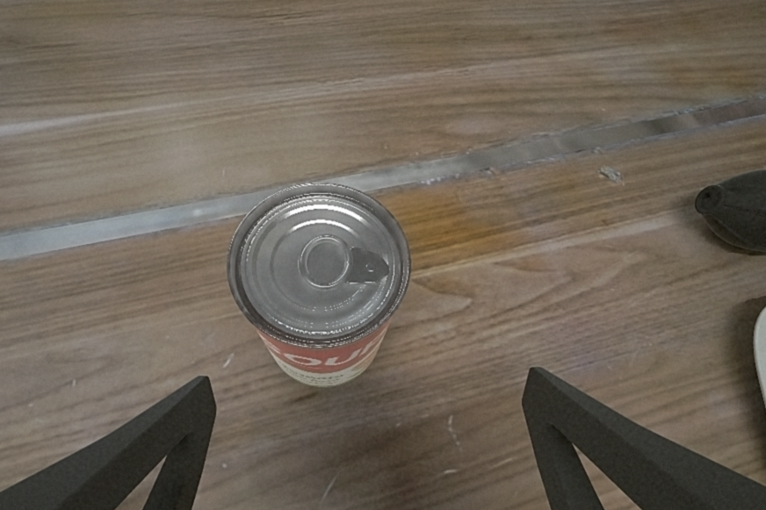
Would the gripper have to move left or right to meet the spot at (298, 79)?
left

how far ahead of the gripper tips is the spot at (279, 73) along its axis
278 mm

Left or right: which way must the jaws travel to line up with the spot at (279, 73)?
left

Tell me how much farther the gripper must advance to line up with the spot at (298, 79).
274 mm

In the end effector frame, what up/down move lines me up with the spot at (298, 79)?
66 mm up

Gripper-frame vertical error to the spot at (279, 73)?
70 mm up

